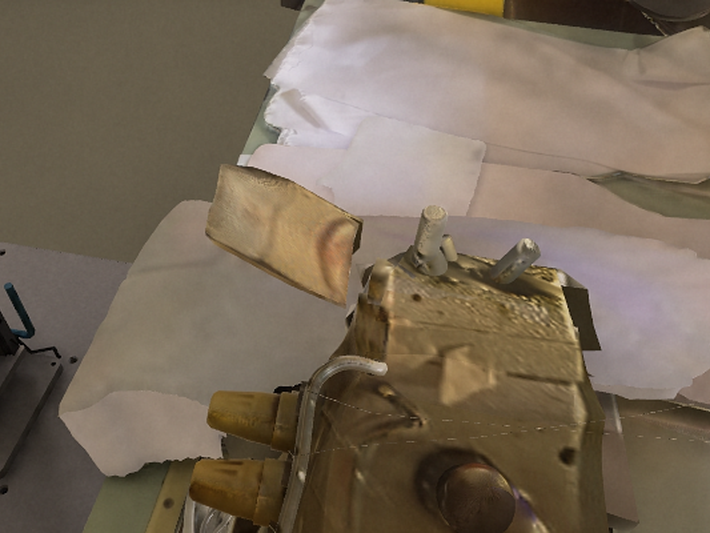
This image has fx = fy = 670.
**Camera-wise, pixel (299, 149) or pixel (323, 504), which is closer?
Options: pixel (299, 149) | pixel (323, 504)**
pixel (323, 504)

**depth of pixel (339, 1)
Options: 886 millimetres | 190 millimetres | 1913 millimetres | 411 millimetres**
886 millimetres

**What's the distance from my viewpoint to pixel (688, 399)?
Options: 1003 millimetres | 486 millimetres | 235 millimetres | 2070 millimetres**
486 millimetres

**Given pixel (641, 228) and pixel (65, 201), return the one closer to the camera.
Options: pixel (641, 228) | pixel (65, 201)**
pixel (641, 228)

